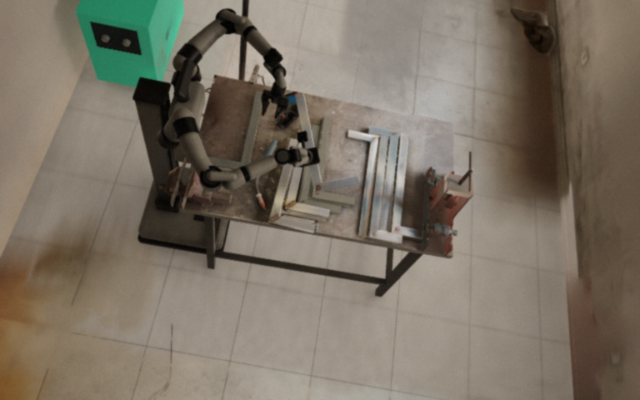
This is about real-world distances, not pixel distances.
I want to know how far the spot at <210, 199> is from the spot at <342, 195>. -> 1.9ft
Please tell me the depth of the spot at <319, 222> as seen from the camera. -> 7.9ft
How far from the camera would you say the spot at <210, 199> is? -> 7.6ft
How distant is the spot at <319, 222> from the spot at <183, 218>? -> 3.3ft
